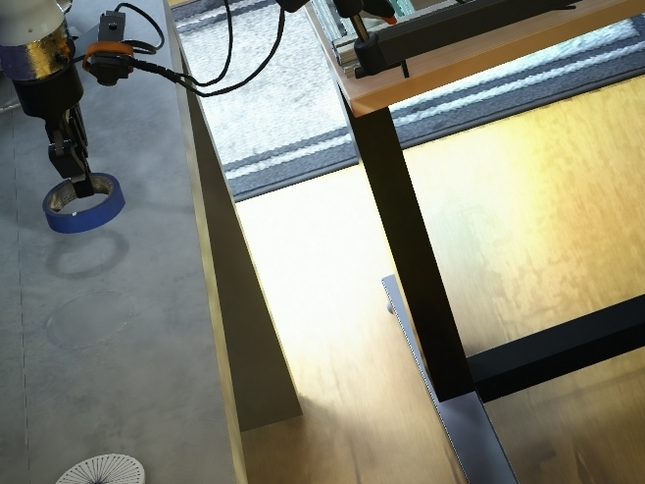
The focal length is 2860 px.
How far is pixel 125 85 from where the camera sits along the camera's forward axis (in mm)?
3757

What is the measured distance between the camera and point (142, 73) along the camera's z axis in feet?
12.382

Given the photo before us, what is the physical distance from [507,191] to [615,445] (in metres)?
0.721

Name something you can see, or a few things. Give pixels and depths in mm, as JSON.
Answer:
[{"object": "blue masking tape", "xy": [59, 191], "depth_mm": 3380}]

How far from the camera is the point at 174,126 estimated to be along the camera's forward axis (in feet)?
11.941

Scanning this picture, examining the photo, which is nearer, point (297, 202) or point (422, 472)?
point (422, 472)

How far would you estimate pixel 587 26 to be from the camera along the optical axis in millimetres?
3522

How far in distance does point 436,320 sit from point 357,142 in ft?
1.044

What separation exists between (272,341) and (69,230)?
980 mm

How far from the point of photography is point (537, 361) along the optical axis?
13.466 ft

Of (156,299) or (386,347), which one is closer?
(156,299)

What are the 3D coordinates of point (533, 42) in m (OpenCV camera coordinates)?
(0.259, -0.244, 3.517)

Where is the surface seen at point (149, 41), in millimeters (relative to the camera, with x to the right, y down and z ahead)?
(-232, -268, 3840)

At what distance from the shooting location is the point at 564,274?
4.474 metres

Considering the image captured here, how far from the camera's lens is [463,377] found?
13.351ft

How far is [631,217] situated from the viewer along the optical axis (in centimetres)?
455.3

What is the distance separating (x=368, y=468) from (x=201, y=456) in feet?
3.825

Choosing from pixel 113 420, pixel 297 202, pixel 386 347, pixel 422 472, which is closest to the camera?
pixel 113 420
